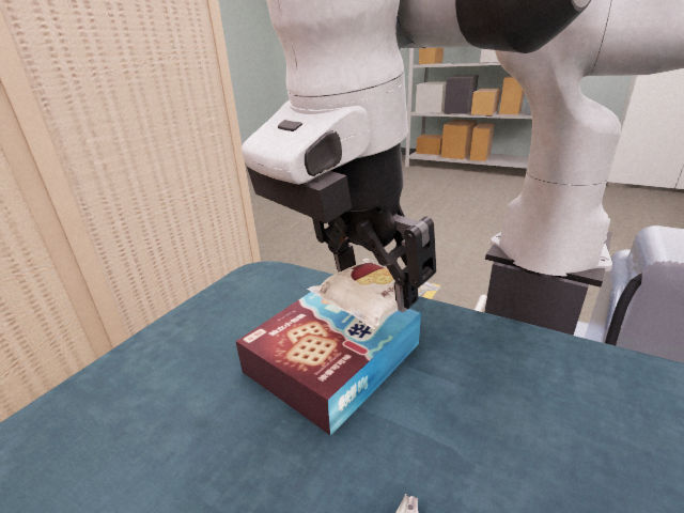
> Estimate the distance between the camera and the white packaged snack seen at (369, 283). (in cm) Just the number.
39.0
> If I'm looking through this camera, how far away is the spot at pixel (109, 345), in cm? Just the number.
87.0
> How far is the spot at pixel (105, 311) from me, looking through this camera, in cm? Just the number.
84.2
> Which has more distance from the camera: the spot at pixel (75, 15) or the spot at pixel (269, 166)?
spot at pixel (75, 15)
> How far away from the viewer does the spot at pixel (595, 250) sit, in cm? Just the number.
59.0
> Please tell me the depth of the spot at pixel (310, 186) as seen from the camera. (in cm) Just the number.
25.6
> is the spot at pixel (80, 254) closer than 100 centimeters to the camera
Yes.
